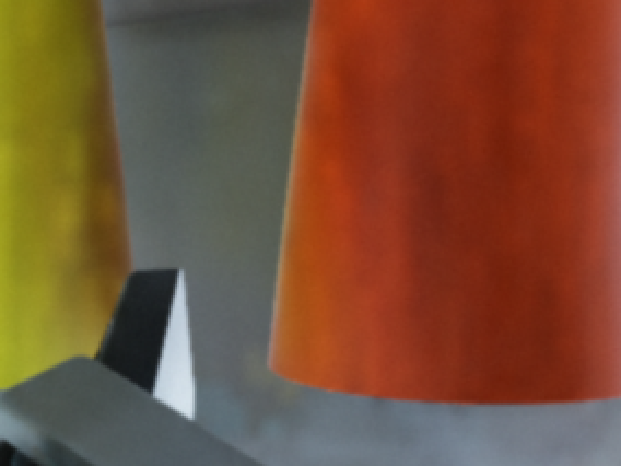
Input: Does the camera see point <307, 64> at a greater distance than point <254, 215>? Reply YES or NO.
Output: NO
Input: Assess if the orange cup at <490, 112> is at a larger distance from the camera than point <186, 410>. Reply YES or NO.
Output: YES
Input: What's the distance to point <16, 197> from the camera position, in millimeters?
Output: It's 225 millimeters away.
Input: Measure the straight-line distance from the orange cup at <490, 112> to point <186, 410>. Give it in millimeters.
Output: ~88 millimeters
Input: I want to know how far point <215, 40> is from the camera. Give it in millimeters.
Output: Around 379 millimeters.
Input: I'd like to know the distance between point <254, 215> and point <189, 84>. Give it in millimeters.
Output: Close to 52 millimeters.
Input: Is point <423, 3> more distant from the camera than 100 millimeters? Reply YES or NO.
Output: YES
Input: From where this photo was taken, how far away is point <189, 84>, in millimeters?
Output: Maybe 391 millimeters.
